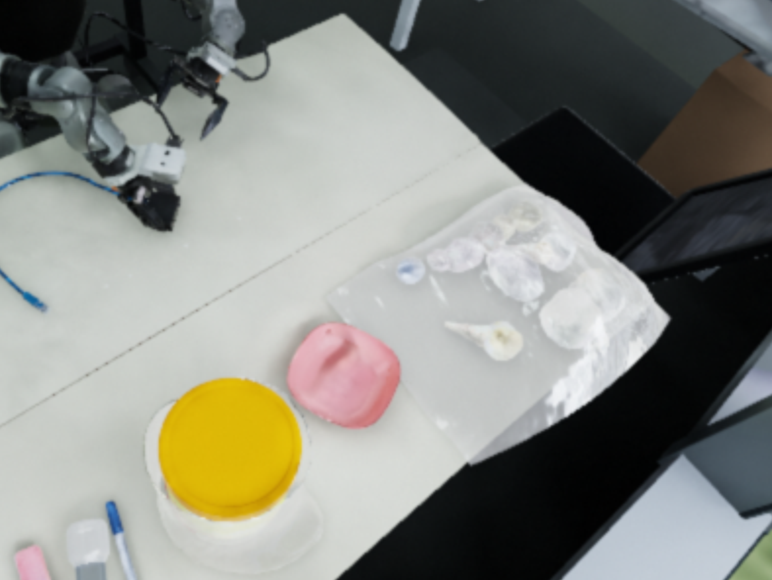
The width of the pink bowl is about 14.3 cm.
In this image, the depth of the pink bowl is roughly 89.5 cm.
